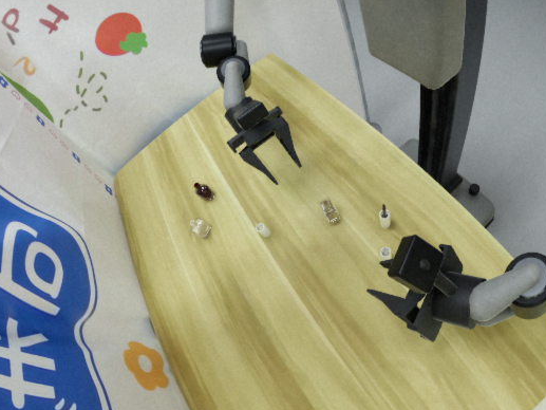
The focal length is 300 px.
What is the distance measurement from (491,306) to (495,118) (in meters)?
1.44

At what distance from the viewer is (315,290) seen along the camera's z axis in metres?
0.48

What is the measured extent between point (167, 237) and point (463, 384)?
2.054 ft

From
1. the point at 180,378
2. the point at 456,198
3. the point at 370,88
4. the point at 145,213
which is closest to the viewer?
the point at 180,378

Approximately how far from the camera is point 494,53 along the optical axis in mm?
1350

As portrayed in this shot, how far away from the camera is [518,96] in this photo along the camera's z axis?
1.19 meters

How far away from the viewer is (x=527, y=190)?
1.01 m

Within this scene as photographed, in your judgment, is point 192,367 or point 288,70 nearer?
point 192,367

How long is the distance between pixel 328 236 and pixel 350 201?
0.240 ft

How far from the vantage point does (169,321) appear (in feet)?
1.80

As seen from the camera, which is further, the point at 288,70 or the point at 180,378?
the point at 288,70

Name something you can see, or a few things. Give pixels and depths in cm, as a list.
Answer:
- glittery nail polish bottle (328, 210): 49.0 cm

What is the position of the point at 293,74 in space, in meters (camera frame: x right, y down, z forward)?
(0.049, -0.334, 0.728)

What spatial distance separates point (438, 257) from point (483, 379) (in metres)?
0.27

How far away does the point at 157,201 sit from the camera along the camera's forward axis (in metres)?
0.70

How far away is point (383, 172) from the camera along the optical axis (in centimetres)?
52.0

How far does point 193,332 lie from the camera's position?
1.713ft

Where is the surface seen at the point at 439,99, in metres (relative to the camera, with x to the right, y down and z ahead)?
(0.380, -0.238, 0.590)
